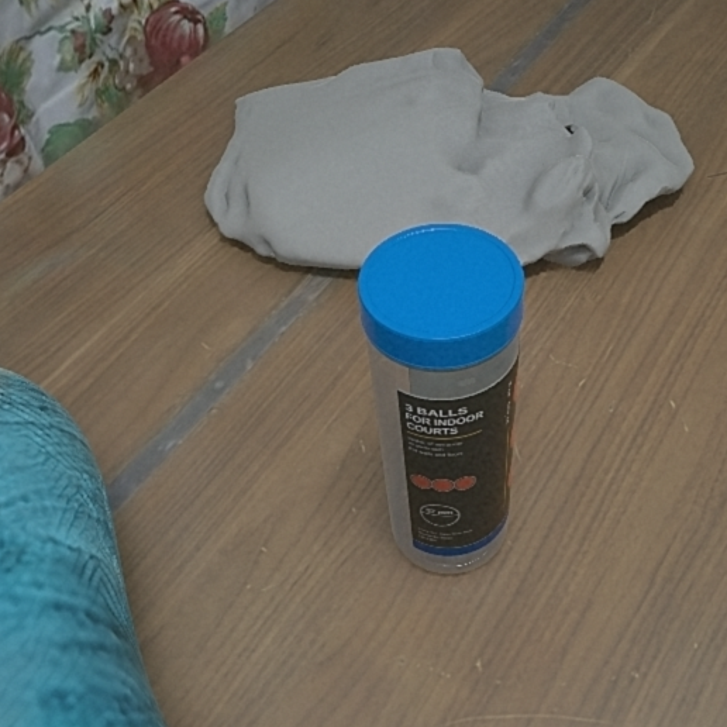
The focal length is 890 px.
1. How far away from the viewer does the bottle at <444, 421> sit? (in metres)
Looks like 0.355 meters.
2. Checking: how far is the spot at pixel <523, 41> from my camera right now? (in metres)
Depth: 0.782 meters.
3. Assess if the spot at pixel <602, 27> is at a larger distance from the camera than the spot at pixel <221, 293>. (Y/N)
Y
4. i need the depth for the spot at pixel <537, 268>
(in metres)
0.598 meters from the camera.
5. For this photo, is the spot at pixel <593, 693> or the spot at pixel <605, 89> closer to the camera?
the spot at pixel <593, 693>
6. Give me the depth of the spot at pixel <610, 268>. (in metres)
The spot at pixel <610, 268> sits about 0.592 meters away.
